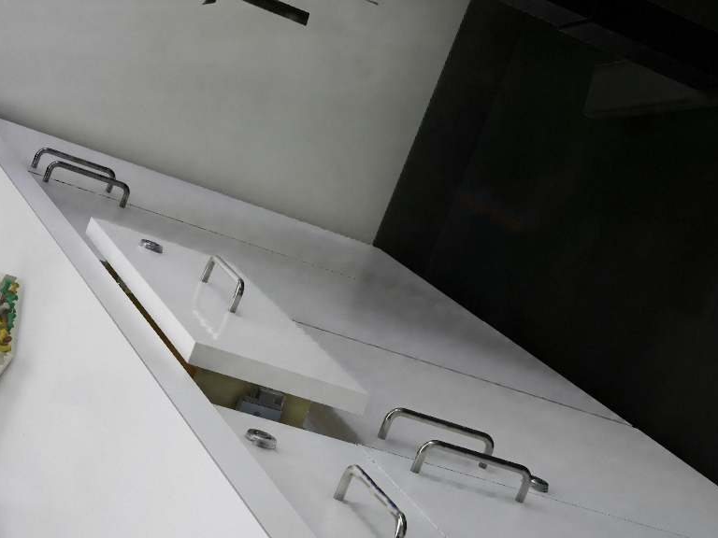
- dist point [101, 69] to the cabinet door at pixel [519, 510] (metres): 1.37
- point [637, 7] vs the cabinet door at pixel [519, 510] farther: point [637, 7]
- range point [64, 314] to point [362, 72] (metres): 1.30
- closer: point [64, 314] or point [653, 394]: point [64, 314]
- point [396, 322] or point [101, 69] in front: point [396, 322]
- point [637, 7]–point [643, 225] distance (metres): 0.39
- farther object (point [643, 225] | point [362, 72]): point [362, 72]
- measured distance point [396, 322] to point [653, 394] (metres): 0.36
